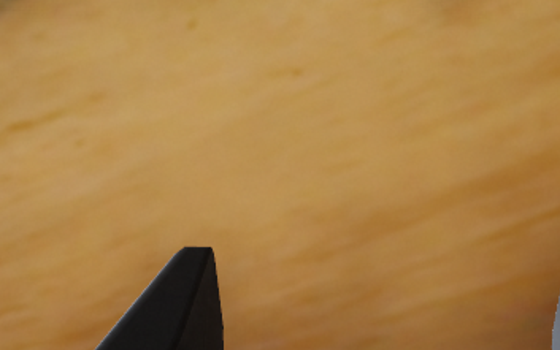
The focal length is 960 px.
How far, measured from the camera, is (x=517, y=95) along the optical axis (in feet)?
0.427

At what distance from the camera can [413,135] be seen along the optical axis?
13.1cm

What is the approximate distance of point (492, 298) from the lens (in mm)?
129

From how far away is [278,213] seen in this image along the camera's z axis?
0.432 ft

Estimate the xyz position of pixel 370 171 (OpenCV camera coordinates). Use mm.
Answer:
(12, 0, 131)

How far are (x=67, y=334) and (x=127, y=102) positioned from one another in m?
0.032

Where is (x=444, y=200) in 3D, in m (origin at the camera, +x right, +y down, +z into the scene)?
(0.022, 0.003, 0.130)

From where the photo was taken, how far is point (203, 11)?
13.3cm

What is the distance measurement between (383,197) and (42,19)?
0.173ft

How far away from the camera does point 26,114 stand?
13.4 centimetres

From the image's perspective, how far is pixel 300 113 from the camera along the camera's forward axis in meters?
0.132

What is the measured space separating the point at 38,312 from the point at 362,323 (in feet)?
0.143

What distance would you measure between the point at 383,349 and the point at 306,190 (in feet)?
0.078

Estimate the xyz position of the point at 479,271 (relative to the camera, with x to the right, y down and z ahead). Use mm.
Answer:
(27, 13, 130)

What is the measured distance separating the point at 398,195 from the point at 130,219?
37 mm

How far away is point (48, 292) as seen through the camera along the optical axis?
0.438 feet

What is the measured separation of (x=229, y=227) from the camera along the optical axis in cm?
13.2

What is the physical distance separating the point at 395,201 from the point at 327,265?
13 millimetres
